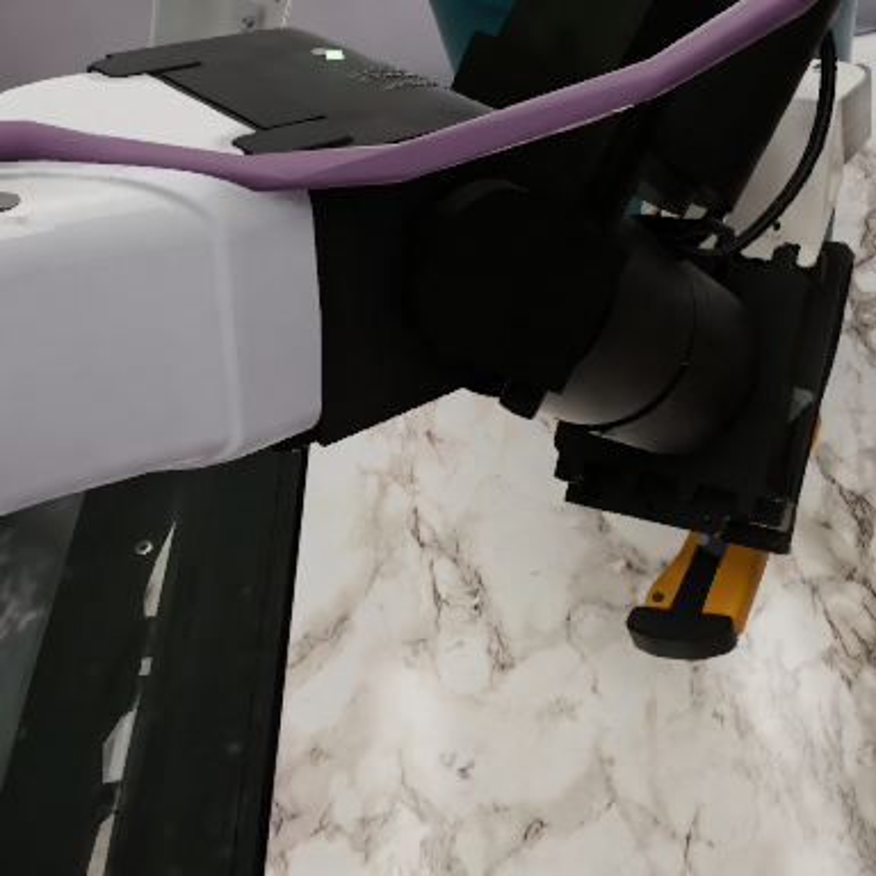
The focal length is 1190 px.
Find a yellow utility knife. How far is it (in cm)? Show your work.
Position in the image: (710, 594)
Edges: (654, 582), (747, 618)
Size in pixels = sqrt((747 - 654)^2 + (618 - 582)^2) = 100 px
Real size ≈ 3.6 cm
Distance from the camera = focal length * real size / size in pixels = 1190 * 3.6 / 100 = 42.8 cm
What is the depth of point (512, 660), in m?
0.59
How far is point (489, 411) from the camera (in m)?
0.72
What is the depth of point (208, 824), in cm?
55.4
